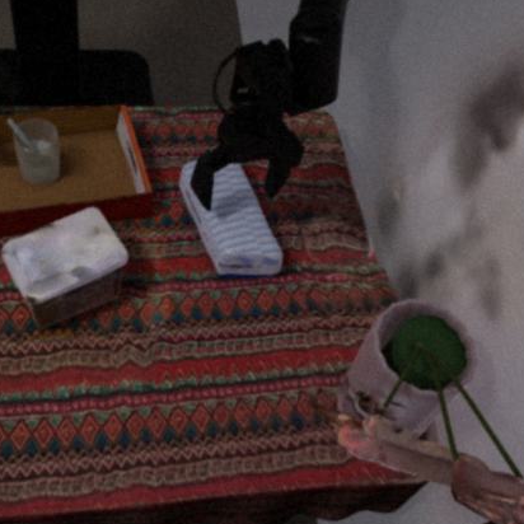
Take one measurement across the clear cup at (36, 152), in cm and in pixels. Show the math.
True size ≈ 11.7 cm
Edge pixels: (34, 118), (39, 185)
Size in the image = √((39 − 34)² + (185 − 118)²) = 67 px
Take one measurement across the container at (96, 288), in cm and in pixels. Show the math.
True size ≈ 14.8 cm
Edge pixels: (31, 314), (120, 284)
Size in the image = √((120 − 31)² + (314 − 284)²) = 94 px
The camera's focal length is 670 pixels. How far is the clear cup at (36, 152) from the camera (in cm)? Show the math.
Distance from the camera = focal length × true size ÷ size in the image = 670 × 11.7 ÷ 67 = 117.0 cm
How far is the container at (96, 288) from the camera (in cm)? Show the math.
Distance from the camera = focal length × true size ÷ size in the image = 670 × 14.8 ÷ 94 = 105.5 cm
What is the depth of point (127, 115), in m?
1.248
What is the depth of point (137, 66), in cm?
200.0
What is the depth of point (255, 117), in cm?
100.8
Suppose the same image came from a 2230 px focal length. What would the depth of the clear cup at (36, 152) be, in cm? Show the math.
Distance from the camera = focal length × true size ÷ size in the image = 2230 × 11.7 ÷ 67 = 389.4 cm
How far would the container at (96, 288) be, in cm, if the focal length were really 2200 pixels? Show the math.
Distance from the camera = focal length × true size ÷ size in the image = 2200 × 14.8 ÷ 94 = 346.4 cm
